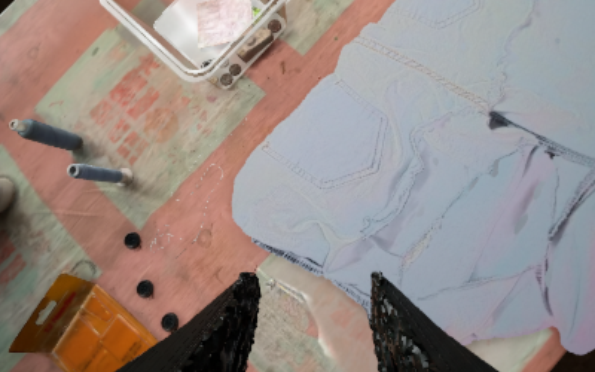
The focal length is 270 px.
Along the viewing direction, how far away is the light blue denim jeans at (534, 64)?
Answer:
269 millimetres
Determine whether the pale pink square at (216, 18) is positioned at a distance of less than 200 millimetres from the camera. Return a boolean.
Answer:
false
In this photo, does the thin blue-grey thread spool at (115, 176) lie less than 700 millimetres from the point the shot was taken from? Return a boolean.
Answer:
true
Please tell me whether the orange packet at (85, 341) or pixel (448, 237) is farther from the camera.
Answer:
the orange packet at (85, 341)
Range to pixel (454, 37)?
Answer:
290 millimetres
